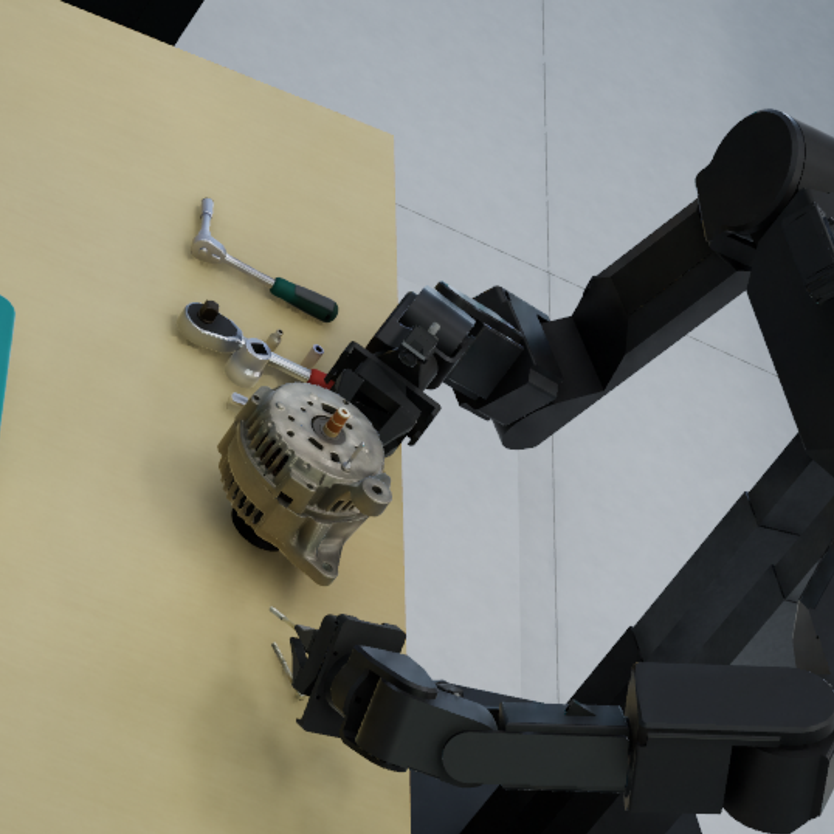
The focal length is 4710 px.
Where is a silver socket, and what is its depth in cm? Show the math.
Location: (250, 355)
Opposite edges: (234, 383), (263, 342)
Size in the image = √((263 − 234)² + (383 − 342)²) = 50 px
Physical size ≈ 4.6 cm
Depth = focal length × physical size / size in the image = 4710 × 4.6 / 50 = 433.3 cm
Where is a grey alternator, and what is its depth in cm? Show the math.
Location: (310, 554)
Opposite edges: (218, 464), (341, 552)
Size in the image = √((341 − 218)² + (552 − 464)²) = 151 px
Physical size ≈ 13.3 cm
Depth = focal length × physical size / size in the image = 4710 × 13.3 / 151 = 414.9 cm
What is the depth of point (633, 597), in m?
5.675
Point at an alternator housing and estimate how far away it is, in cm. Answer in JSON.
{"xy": [310, 479], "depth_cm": 405.4}
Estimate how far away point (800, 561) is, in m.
4.384
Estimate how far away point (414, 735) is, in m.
3.808
